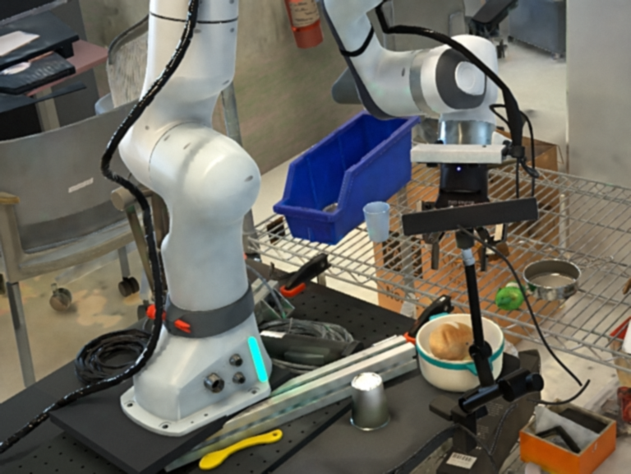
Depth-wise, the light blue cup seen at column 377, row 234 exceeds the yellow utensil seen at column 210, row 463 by 2 ft.
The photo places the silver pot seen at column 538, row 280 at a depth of 6 ft.
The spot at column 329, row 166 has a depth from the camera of 7 ft.
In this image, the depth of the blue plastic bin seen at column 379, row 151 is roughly 7 ft.
